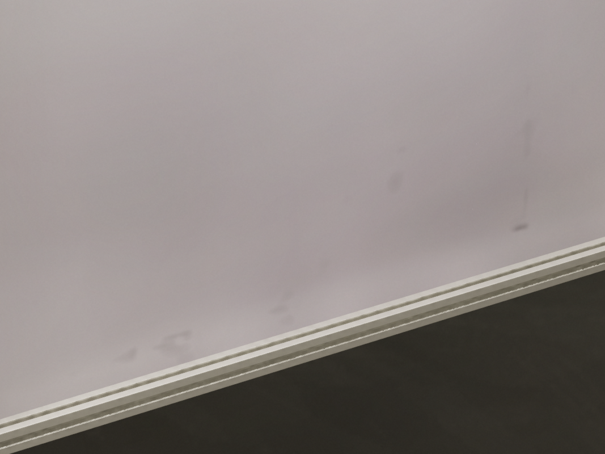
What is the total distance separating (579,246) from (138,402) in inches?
25.65

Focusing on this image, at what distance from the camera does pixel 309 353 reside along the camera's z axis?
2.990 metres

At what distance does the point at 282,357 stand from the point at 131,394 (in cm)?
21.0

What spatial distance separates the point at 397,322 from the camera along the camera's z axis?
10.039 feet

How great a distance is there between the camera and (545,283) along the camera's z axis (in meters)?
3.162

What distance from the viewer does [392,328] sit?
3.048 metres

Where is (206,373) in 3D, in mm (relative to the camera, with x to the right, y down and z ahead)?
(-111, 169, 2912)

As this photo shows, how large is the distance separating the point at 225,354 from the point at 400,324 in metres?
0.240

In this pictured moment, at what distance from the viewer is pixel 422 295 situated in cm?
308.2

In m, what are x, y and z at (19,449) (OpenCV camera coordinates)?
(-0.315, 0.248, 2.806)

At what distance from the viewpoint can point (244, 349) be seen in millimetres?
2956

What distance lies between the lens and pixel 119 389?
9.432 feet

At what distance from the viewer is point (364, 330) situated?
302.3 cm

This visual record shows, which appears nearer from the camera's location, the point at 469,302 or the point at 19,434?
the point at 19,434

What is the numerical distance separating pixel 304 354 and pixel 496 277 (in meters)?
0.297

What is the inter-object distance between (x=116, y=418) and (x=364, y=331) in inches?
13.59

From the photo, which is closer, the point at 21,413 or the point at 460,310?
the point at 21,413

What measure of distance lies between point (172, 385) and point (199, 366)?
0.054 m

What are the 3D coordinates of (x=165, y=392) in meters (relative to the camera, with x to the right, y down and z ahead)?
(-0.158, 0.191, 2.902)

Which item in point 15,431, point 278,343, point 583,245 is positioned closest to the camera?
point 15,431

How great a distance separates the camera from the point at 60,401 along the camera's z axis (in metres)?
2.845

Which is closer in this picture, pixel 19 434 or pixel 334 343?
pixel 19 434

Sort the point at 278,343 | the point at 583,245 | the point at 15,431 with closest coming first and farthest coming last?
the point at 15,431, the point at 278,343, the point at 583,245
